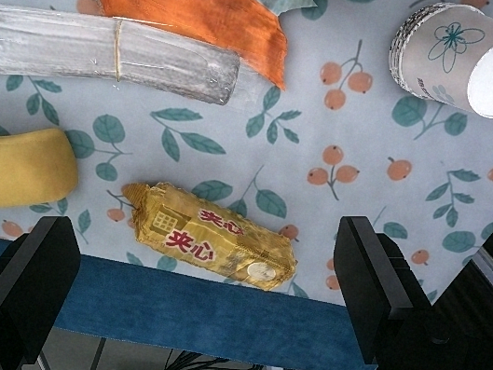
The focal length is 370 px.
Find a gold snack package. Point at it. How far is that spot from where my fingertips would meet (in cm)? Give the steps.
Where the fingertips would meet: at (206, 226), depth ~ 12.5 cm
Gold snack package: at (177, 212), depth ~ 34.9 cm
Ahead = object depth - fingertip depth = 34.9 - 12.5 = 22.4 cm
Right of the fingertips ~ -4.2 cm
Down from the fingertips ~ 0.9 cm
Straight-line distance = sqrt(ahead**2 + right**2 + down**2) = sqrt(22.4**2 + (-4.2)**2 + 0.9**2) = 22.8 cm
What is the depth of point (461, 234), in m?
0.414
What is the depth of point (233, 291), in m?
0.465
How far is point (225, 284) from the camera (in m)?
0.460
